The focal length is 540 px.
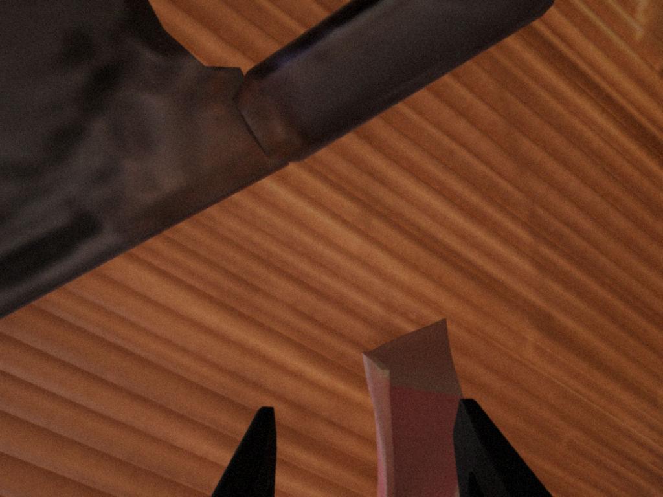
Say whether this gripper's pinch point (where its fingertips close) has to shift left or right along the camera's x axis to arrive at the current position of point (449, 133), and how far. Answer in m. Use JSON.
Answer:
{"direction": "right", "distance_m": 0.030}

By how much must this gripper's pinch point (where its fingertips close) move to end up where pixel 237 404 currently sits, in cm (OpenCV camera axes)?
(-3.5, 0.5, 2.9)

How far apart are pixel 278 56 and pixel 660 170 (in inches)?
6.05

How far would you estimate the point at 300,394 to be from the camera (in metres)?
0.160

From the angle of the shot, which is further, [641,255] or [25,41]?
[641,255]

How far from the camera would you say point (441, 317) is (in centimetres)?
17.5

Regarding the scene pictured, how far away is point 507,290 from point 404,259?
40mm

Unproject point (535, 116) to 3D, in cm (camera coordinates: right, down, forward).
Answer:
(6.9, -4.5, 18.3)

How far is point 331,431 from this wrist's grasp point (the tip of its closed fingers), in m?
0.041

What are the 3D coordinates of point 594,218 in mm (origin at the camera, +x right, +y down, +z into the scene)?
(95, -11, 195)

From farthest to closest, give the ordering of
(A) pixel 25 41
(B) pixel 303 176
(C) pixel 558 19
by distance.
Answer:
(C) pixel 558 19, (B) pixel 303 176, (A) pixel 25 41

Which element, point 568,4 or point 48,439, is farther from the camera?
point 568,4

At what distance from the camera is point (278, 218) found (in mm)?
156

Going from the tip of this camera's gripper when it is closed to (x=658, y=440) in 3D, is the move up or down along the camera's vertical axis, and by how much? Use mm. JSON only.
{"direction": "down", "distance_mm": 35}

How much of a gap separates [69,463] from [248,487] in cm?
7.0

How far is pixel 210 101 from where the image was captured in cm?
13.7

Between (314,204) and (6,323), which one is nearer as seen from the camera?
(6,323)

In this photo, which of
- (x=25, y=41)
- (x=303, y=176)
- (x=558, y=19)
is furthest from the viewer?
(x=558, y=19)

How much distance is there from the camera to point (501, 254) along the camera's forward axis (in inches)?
7.13

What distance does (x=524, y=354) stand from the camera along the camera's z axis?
0.611ft

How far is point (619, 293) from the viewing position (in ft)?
0.657

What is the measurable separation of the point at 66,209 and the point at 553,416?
0.557 feet

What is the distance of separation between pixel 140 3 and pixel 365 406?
0.128 metres

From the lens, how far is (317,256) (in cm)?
16.0

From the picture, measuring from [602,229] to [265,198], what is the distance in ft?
0.406

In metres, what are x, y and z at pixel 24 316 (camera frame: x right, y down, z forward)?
(-0.077, 0.017, 0.135)

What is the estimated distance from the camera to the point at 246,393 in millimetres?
155
